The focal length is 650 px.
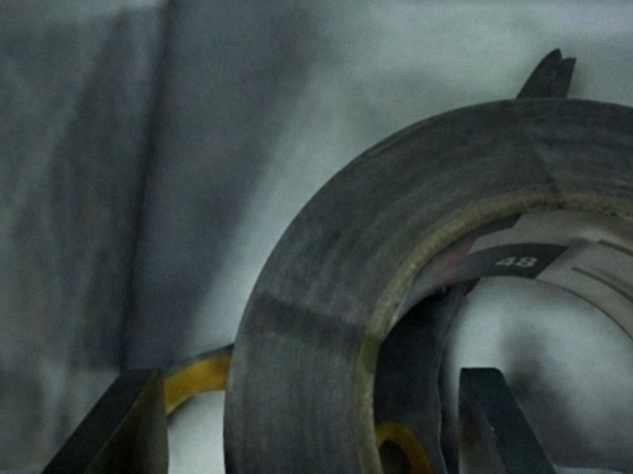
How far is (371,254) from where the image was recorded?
0.12 metres

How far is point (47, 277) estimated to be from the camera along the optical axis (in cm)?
16.0

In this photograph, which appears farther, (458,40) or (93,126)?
(458,40)

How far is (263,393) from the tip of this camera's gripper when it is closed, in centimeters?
1.1

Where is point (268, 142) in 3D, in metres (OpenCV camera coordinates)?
(-0.016, -0.032, 0.218)

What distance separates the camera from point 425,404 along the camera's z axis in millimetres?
162

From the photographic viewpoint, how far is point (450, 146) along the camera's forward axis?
130 millimetres

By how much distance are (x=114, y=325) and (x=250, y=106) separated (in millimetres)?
87

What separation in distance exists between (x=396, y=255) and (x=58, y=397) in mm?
95

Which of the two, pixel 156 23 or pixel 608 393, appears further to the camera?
pixel 156 23

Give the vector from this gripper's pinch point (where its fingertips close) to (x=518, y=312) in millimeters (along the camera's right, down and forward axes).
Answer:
(57, -10, 62)

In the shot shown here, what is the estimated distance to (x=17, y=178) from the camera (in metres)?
0.15

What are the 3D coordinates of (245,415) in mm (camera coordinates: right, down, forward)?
(-12, 31, 112)

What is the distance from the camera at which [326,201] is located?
12.7cm

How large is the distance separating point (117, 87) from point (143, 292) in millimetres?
64

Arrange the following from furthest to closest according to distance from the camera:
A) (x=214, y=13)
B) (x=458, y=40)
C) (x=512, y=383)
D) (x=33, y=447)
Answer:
1. (x=214, y=13)
2. (x=458, y=40)
3. (x=512, y=383)
4. (x=33, y=447)

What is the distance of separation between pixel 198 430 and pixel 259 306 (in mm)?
78

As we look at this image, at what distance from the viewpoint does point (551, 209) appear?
12.5 cm

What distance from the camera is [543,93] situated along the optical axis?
0.20m

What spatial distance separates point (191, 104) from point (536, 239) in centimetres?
13.7

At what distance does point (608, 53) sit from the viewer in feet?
0.69

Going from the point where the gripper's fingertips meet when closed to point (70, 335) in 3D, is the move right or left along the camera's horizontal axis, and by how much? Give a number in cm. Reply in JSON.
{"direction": "left", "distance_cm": 6.3}

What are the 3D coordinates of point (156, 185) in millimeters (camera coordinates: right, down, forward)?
(-54, -17, 218)

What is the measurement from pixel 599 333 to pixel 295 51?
0.14 meters

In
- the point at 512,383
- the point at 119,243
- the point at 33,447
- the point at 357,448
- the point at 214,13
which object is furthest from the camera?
the point at 214,13

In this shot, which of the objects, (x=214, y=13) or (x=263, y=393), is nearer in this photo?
(x=263, y=393)
